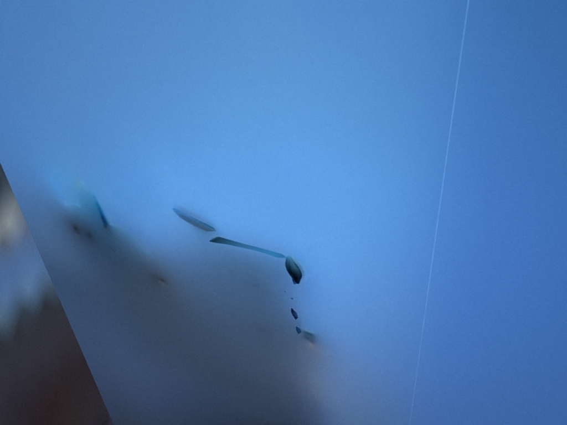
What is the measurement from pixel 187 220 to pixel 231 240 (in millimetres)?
73

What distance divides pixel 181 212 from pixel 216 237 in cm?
6.3

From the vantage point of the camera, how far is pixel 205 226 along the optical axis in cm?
68.7

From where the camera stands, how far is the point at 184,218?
70.1 cm

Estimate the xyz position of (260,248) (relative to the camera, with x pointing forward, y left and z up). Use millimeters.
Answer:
(668, 33, -51)

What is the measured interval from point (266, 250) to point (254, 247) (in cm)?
1.9

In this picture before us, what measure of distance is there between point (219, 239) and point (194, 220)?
0.153 ft

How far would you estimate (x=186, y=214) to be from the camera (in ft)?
2.250

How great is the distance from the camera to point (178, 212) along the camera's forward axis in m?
0.698

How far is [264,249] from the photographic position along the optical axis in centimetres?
66.5

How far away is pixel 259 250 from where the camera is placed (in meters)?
0.666

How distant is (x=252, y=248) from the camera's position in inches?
26.43

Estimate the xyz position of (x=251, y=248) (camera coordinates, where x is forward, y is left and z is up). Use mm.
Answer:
(672, 46, -52)

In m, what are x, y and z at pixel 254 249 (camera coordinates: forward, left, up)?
(0.669, 0.041, -0.054)

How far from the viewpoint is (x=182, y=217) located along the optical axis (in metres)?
0.700

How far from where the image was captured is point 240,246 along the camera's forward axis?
68.0cm
